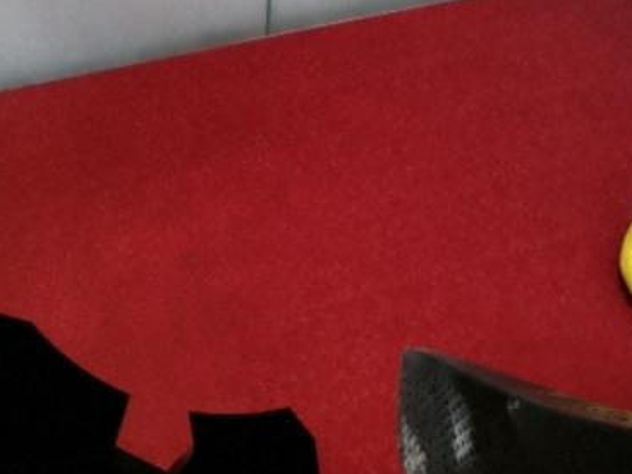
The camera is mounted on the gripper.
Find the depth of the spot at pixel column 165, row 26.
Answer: Maybe 38.7 centimeters.
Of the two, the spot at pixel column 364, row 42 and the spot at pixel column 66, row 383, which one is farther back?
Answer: The spot at pixel column 364, row 42 sits farther back.
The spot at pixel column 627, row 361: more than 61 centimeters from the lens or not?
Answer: no
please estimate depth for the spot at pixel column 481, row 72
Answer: Roughly 40.9 centimeters from the viewpoint.
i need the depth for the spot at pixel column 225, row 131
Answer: It's 36.1 centimeters away.
